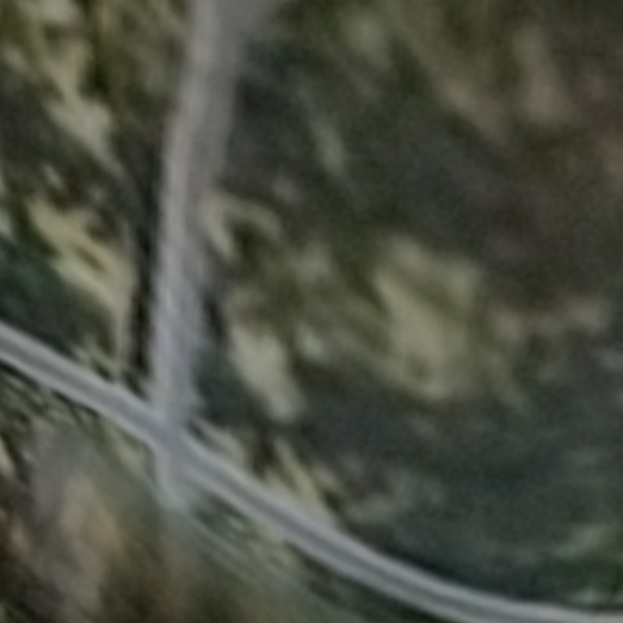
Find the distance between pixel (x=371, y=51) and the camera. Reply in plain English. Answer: 0.298 m.
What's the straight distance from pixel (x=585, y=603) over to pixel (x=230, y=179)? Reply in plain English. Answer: Estimated: 0.111 m.
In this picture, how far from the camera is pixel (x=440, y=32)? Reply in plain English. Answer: About 0.288 m.
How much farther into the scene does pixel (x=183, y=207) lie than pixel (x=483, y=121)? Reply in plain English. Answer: By about 0.046 m.
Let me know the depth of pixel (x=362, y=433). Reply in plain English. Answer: About 0.340 m.
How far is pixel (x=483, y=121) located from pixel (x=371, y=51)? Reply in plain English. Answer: Best guess: 0.023 m.
